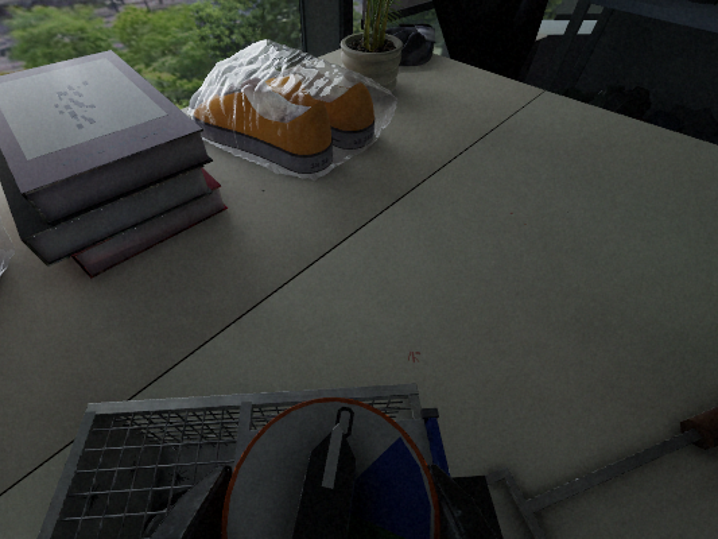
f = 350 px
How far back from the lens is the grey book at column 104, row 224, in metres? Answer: Around 0.320 m.
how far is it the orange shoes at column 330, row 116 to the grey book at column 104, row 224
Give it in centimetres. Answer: Just about 27.6 cm.
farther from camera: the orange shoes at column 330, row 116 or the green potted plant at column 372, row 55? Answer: The green potted plant is farther.
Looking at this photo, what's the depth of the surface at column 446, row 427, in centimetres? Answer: It's about 27.1 cm away.
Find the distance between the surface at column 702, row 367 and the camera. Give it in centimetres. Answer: It's 31.7 cm away.
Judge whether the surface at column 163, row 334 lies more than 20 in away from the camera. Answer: Nope
